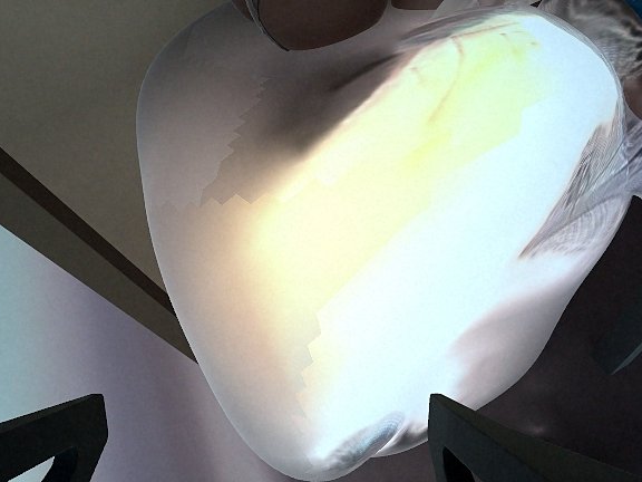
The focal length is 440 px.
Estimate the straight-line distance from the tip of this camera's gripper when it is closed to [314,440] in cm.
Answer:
28.1

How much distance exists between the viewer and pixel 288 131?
0.273 metres

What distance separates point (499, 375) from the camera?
1.952ft

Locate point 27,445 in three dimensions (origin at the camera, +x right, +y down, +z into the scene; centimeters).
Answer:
(-6.0, 4.2, 9.0)

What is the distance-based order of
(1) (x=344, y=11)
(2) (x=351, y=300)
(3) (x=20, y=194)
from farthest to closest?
(3) (x=20, y=194) > (1) (x=344, y=11) > (2) (x=351, y=300)

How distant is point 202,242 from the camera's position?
285 mm

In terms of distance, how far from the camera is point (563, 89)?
0.867 feet

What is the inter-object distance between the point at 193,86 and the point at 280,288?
7.93 inches

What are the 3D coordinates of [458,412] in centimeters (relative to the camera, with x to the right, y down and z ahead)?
(3.1, 3.9, 9.9)

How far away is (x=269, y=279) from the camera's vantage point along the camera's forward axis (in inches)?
10.50

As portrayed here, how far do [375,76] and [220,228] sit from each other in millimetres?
135

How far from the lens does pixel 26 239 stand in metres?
0.530

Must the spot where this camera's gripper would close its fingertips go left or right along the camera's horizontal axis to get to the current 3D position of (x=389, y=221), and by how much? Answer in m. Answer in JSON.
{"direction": "right", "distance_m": 0.054}

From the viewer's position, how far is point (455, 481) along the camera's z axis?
0.103 m

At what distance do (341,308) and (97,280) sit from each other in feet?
1.592

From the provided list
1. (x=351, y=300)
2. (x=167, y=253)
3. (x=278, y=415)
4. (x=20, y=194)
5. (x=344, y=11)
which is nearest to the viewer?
(x=351, y=300)

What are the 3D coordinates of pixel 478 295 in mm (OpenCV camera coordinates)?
(125, 43, 347)

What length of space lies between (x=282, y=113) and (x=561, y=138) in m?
0.175

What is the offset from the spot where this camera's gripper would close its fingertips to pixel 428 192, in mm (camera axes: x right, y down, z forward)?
(77, -76, 129)

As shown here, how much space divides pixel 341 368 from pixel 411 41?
22.3 cm

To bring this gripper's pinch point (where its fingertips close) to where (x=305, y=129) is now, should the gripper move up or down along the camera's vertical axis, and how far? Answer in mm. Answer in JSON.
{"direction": "up", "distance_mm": 116}

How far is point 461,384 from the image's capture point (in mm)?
565

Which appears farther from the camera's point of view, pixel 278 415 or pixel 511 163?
pixel 278 415

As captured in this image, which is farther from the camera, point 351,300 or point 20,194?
point 20,194

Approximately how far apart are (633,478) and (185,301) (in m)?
0.293

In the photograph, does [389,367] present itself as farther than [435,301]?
Yes

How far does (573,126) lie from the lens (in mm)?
274
